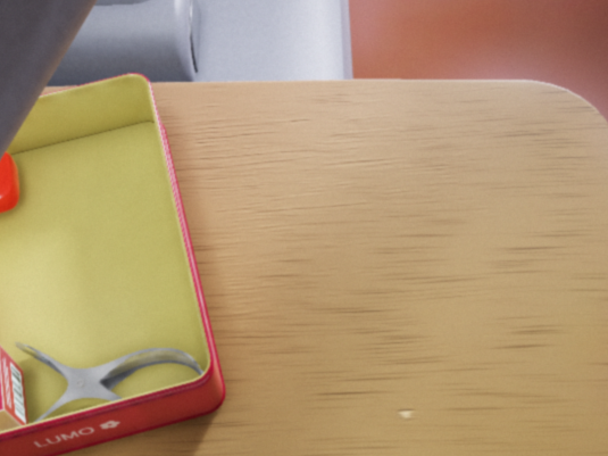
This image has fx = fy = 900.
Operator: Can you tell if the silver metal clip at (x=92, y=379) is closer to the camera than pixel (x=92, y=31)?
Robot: Yes
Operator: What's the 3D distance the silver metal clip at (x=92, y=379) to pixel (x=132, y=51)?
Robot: 58.0 centimetres
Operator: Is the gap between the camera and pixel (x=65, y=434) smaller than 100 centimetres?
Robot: Yes
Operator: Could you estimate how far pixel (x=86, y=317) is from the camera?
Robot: 59.7 centimetres
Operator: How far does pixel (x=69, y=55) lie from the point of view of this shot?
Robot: 104.8 centimetres
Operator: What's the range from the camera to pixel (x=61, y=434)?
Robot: 52.9 centimetres
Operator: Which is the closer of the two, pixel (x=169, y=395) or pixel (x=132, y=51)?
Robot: Pixel (x=169, y=395)
